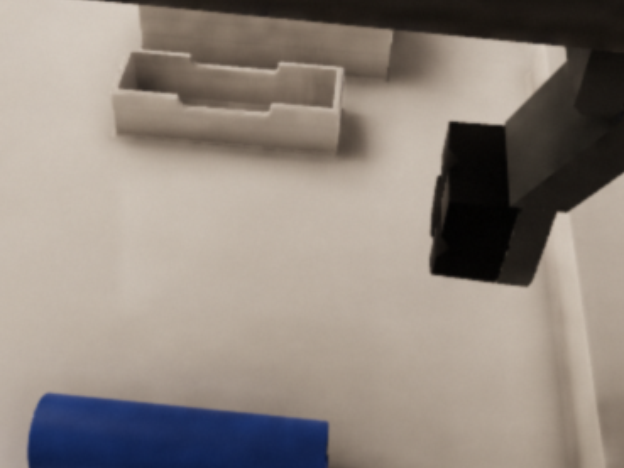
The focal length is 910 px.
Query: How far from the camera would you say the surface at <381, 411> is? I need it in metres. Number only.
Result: 0.17
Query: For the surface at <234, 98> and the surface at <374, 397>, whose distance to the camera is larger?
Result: surface at <234, 98>
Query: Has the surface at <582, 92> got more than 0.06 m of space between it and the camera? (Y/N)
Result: Y
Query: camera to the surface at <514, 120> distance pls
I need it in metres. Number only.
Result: 0.13
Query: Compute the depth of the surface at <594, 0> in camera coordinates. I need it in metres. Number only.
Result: 0.09
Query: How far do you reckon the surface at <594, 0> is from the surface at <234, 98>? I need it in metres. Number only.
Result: 0.15
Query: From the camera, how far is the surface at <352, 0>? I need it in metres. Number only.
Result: 0.09
